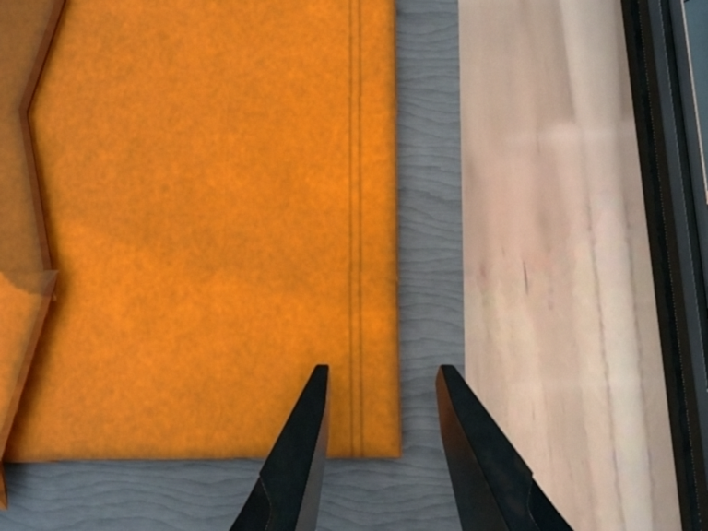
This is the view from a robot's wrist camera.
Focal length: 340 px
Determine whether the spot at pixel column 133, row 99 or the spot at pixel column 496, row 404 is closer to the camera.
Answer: the spot at pixel column 133, row 99
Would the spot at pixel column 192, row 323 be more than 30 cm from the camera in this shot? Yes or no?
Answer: no
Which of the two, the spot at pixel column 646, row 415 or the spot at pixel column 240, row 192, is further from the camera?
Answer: the spot at pixel column 646, row 415
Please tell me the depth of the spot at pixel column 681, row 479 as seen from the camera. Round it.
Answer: 20 cm
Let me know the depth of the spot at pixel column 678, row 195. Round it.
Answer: 19 cm
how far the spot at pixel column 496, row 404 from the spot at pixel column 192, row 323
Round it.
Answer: 18 cm
